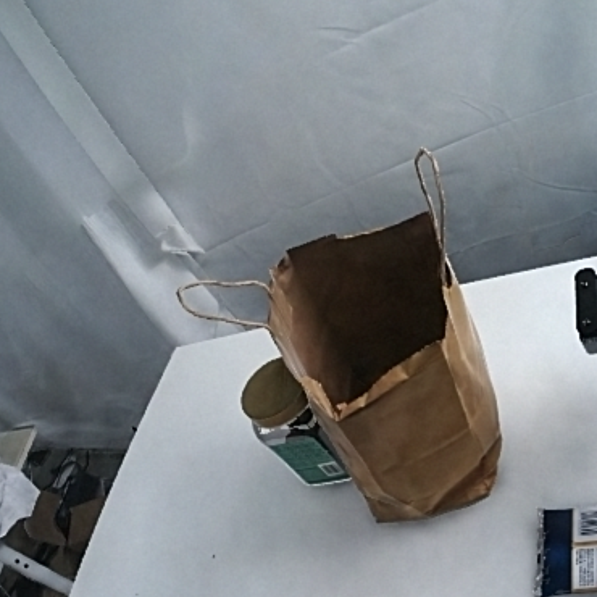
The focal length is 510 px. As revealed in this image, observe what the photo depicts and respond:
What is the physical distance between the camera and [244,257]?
1133 millimetres

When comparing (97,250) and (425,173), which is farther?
(97,250)

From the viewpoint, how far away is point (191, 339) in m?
1.233

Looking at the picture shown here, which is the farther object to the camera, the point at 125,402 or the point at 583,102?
the point at 125,402

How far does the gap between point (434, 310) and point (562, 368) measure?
18.2 cm

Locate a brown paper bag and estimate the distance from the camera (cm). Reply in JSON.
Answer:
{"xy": [413, 399], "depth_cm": 38.6}

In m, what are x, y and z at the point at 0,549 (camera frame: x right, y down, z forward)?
(-0.788, 0.620, 1.048)

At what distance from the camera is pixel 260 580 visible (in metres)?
0.569

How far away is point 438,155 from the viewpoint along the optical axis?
2.764ft

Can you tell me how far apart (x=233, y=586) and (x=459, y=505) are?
0.310 meters

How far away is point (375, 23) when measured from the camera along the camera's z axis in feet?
2.327

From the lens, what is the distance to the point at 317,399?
39.8 cm

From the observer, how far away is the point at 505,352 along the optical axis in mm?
631

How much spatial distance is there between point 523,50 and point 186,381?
0.841 meters

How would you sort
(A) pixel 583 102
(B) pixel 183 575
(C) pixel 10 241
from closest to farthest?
(B) pixel 183 575, (A) pixel 583 102, (C) pixel 10 241

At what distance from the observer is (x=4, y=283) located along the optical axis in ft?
3.748

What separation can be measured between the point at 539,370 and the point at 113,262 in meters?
0.891

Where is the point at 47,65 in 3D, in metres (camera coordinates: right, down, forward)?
(-0.516, -0.468, 0.874)
